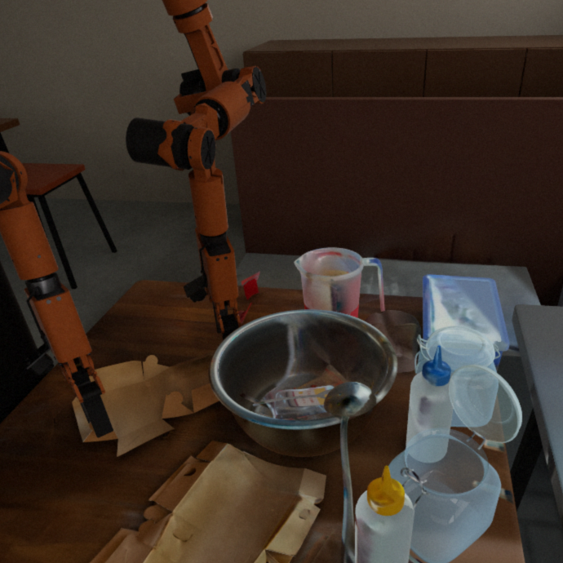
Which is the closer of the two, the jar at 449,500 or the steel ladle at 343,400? Weighing the jar at 449,500 against the steel ladle at 343,400 for camera distance, the nearer is the jar.
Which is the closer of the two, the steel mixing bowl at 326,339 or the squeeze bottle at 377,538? Weighing the steel mixing bowl at 326,339 against the squeeze bottle at 377,538 for camera distance, the nearer is the squeeze bottle.
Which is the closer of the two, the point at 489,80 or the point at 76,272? Weighing the point at 489,80 against the point at 76,272 for camera distance, the nearer is the point at 489,80.
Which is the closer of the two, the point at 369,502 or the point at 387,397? Weighing the point at 369,502 against the point at 387,397 for camera distance, the nearer is the point at 369,502.
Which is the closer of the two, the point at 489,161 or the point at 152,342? Weighing the point at 489,161 against the point at 152,342 for camera distance, the nearer is the point at 152,342.
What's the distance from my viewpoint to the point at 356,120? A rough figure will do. Along the camera's viewing axis, the point at 356,120 is 1.45 m out.
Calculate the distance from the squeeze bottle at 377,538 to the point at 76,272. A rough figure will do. Straight-line distance, the squeeze bottle at 377,538 to the point at 76,272: 2.47 m.
